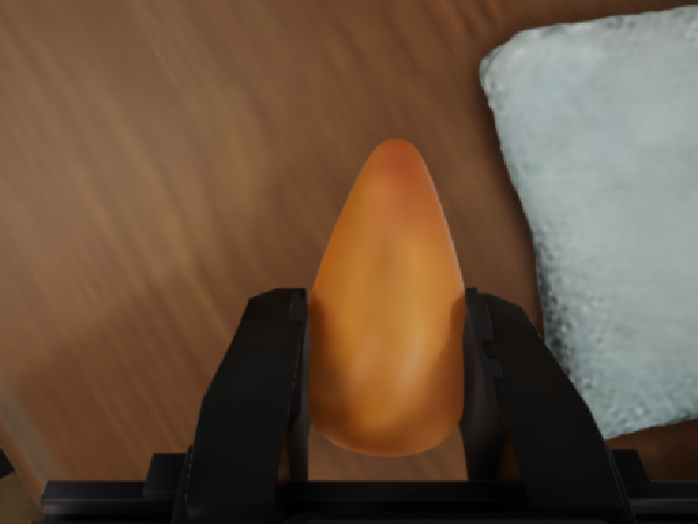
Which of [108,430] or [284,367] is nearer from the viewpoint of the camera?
[284,367]

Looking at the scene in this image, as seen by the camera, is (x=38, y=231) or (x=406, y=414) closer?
(x=406, y=414)

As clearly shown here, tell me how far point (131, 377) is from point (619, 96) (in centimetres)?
14.8

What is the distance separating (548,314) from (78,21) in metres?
0.146

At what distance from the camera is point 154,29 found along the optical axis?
17.7 cm

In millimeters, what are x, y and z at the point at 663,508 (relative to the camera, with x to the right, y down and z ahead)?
(44, 34, 93)

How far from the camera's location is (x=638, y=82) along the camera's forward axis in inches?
6.51

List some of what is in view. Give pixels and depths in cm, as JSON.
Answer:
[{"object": "orange toy carrot", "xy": [415, 377], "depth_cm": 10.9}]

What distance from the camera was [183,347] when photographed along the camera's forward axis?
183 mm

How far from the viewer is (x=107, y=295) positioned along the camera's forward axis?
0.600ft

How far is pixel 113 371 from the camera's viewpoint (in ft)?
0.606

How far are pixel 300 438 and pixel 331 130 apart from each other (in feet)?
0.329

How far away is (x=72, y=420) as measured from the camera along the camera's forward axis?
0.611 ft

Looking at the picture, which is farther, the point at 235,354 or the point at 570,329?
the point at 570,329

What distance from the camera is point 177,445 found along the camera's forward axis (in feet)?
0.610

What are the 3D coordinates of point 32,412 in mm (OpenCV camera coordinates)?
(-88, 42, 186)

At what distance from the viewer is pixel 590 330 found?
0.172m

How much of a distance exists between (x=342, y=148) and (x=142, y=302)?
0.226 feet
